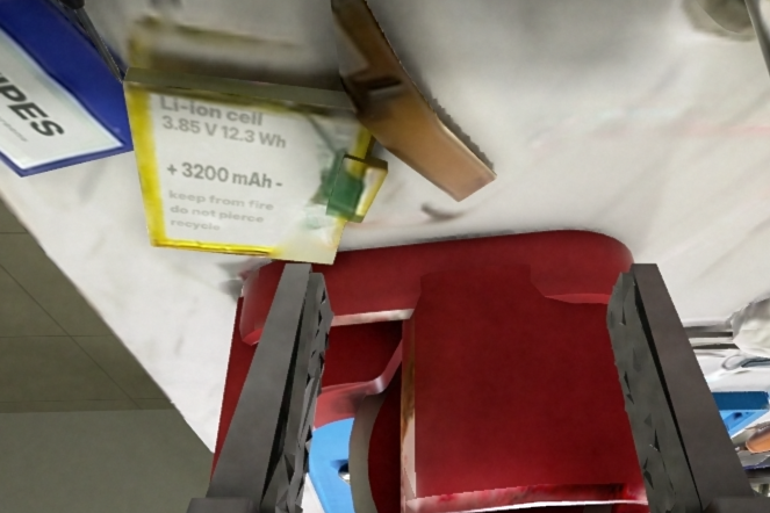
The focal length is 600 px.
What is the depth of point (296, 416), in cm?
8.6
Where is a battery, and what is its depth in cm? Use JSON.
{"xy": [210, 141], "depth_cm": 16.2}
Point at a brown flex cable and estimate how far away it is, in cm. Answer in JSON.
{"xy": [400, 109], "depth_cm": 15.7}
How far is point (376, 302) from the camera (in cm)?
21.0
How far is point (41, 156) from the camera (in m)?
0.174
